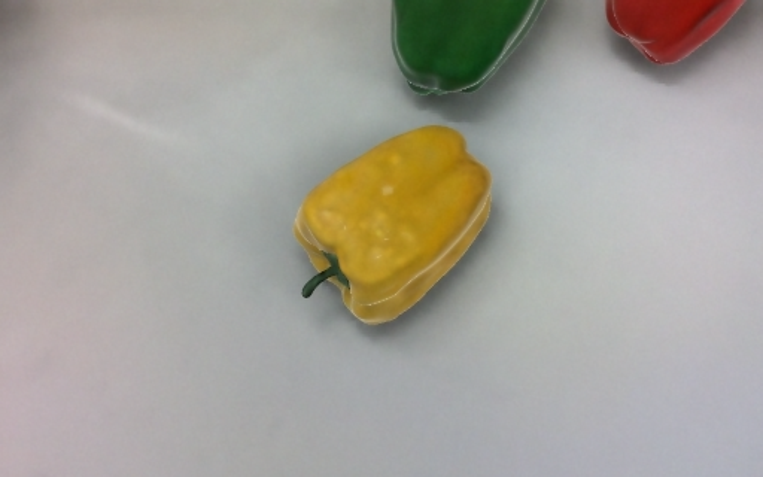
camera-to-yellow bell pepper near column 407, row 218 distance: 60 cm
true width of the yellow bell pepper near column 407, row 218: 10 cm
